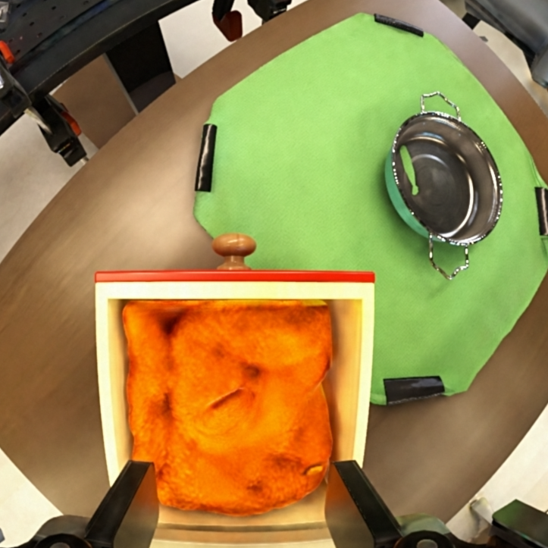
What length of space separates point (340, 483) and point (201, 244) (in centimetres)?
18.0

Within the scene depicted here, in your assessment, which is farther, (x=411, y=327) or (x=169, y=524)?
(x=411, y=327)

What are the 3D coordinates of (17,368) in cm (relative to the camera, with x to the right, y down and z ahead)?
(-19.9, 7.1, 20.3)

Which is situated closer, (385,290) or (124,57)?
(385,290)

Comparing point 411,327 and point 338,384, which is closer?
point 338,384

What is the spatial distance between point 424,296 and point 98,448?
10.71 inches

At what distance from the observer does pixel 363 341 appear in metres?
0.134

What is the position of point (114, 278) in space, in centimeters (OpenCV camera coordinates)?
(-6.3, 0.1, 12.4)

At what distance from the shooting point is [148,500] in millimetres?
70

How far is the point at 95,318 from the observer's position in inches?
8.40

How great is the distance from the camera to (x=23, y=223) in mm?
876

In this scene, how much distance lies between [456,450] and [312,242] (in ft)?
0.716

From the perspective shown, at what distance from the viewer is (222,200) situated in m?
0.225

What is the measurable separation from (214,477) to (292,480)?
0.124ft

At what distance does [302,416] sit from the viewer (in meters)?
0.154

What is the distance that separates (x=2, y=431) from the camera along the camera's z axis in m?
0.197

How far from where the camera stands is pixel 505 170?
25.6 cm

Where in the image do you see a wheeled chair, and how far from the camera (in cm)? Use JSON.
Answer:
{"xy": [543, 69], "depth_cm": 53.1}

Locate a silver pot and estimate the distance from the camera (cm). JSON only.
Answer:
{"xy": [428, 137], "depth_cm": 24.4}
